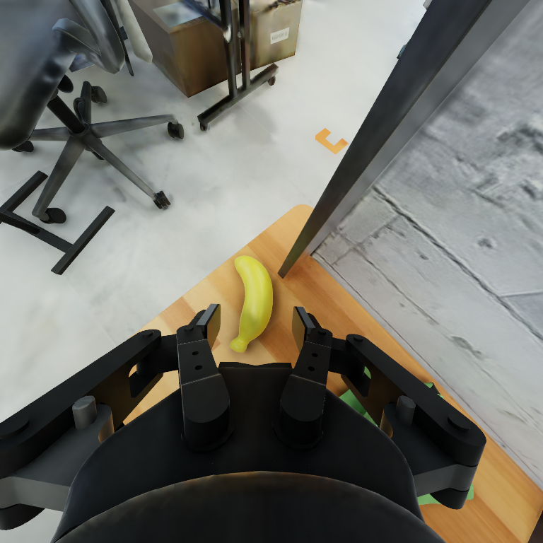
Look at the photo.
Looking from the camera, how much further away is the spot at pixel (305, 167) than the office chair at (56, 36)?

About 49.0 cm.

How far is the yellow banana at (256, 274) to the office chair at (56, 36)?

About 81.4 cm.

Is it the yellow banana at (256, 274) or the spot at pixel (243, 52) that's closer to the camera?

The yellow banana at (256, 274).

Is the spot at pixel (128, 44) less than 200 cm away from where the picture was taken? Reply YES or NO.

YES.

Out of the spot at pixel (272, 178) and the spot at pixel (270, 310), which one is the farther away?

The spot at pixel (272, 178).

